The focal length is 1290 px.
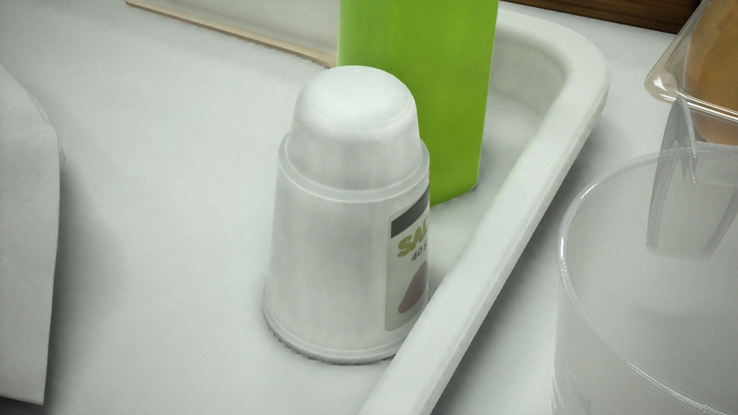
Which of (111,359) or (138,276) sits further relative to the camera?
(138,276)

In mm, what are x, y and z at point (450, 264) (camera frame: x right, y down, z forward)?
(23, 16, 364)

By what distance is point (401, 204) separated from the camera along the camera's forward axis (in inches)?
12.17

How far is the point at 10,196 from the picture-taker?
0.321 metres

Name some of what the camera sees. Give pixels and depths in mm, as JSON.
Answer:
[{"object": "white shaker", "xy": [344, 306], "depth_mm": 322}, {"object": "wooden utensil", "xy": [324, 60], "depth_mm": 440}]

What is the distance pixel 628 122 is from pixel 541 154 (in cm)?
8.2

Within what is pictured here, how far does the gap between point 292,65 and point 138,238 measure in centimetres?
10.1

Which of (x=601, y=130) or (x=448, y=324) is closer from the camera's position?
(x=448, y=324)

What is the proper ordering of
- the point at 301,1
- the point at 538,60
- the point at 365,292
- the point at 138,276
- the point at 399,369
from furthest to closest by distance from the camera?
the point at 301,1 → the point at 538,60 → the point at 138,276 → the point at 365,292 → the point at 399,369

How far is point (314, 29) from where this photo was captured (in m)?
0.444

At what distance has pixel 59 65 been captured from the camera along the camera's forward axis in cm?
43.4

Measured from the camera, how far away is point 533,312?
0.359 meters

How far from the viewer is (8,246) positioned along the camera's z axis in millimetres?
314

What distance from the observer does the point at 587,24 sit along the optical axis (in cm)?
48.2

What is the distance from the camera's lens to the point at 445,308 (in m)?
0.312

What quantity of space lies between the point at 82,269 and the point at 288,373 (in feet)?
0.228

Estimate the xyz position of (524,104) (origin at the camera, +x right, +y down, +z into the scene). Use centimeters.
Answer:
(5.1, -3.4, 42.3)
